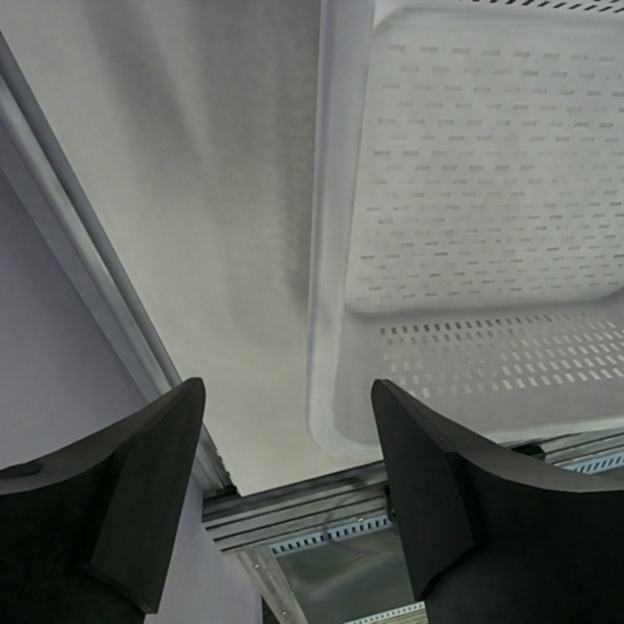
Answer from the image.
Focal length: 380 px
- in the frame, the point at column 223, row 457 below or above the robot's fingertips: below
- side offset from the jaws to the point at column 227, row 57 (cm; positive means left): 3.4
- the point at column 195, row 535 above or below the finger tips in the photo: below
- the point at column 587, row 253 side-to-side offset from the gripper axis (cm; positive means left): -23.8
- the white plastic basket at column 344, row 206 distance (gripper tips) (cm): 6.5
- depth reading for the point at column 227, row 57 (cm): 19.6
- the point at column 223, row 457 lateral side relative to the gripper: left
